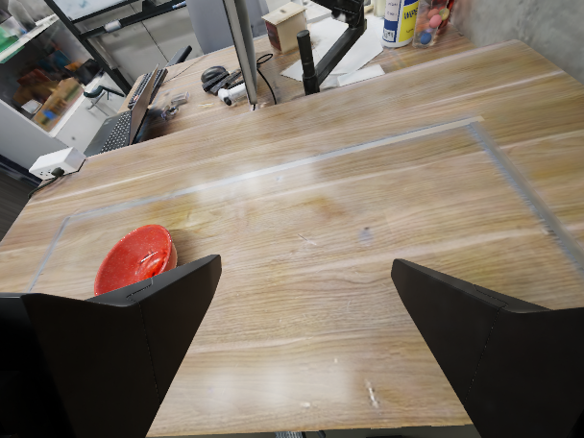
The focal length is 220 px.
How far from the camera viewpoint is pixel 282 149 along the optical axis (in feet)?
1.81

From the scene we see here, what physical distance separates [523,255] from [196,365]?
522 millimetres

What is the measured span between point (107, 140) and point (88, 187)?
357 millimetres

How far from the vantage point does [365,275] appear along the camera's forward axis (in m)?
0.35

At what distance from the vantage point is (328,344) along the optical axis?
0.31 metres

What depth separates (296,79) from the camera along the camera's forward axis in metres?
0.83

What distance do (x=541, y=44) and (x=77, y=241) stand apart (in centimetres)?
121.3

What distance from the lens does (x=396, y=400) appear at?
264mm

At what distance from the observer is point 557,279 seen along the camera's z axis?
284 mm

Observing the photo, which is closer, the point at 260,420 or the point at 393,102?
the point at 260,420

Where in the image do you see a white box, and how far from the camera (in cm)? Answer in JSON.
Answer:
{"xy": [49, 162], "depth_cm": 71.6}

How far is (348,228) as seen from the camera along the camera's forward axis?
1.308ft

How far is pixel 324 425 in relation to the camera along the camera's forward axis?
0.883 feet

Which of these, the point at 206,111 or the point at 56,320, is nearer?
the point at 56,320

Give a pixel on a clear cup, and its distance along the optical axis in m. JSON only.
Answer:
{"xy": [426, 22], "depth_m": 0.682}

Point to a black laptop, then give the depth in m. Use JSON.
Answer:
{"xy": [115, 128], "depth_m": 0.954}

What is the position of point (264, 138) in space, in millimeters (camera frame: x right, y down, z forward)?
(-72, -215, 590)

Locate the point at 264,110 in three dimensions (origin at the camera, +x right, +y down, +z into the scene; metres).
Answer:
(-0.080, -0.321, 0.657)

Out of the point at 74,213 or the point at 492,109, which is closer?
the point at 492,109

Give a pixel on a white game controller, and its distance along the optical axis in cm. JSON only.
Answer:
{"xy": [230, 97], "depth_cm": 82.4}

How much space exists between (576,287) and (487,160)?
0.767 feet

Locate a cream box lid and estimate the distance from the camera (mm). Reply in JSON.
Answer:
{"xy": [275, 17], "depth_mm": 914}
